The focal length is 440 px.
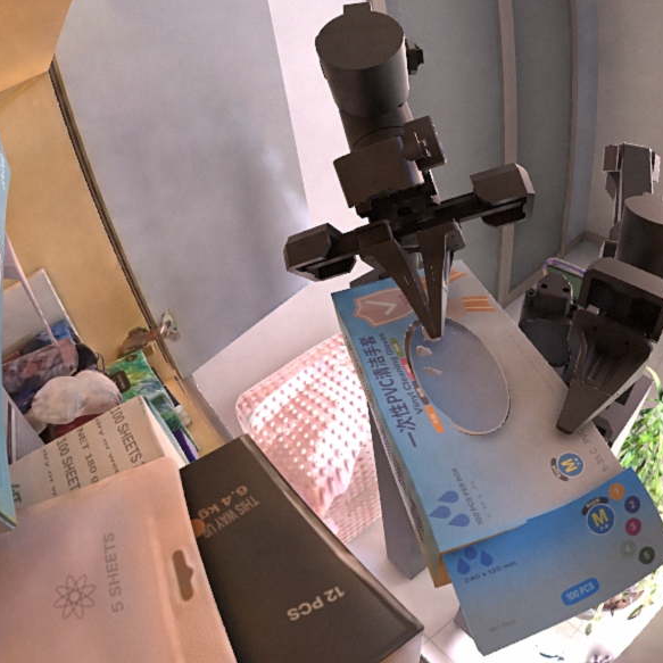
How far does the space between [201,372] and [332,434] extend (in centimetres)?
52.9

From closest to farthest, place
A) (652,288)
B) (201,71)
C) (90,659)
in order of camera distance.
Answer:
(90,659)
(652,288)
(201,71)

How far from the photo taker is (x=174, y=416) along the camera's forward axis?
2.009ft

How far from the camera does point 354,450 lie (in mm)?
1364

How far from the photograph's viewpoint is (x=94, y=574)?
0.19 m

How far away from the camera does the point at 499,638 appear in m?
0.15

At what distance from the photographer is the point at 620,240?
0.988 ft

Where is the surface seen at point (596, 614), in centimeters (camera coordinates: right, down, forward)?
(70.0, 74.6, 85.6)

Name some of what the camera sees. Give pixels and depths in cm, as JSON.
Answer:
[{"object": "leafy plant", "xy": [637, 463], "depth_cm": 74.4}, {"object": "blue glove box", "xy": [505, 521], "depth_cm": 19.9}, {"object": "flat beige packet", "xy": [105, 560], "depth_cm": 19.5}]

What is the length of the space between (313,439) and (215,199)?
0.86m

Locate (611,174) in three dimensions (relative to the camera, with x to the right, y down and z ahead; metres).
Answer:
(0.383, -0.213, 0.497)

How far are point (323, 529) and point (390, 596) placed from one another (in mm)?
52

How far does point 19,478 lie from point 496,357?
1.277 ft

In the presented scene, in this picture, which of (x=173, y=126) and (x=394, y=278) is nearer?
(x=394, y=278)

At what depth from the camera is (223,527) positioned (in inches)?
8.85

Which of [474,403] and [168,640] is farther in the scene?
[474,403]

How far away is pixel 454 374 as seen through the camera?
0.941ft

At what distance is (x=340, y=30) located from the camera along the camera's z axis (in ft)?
0.79
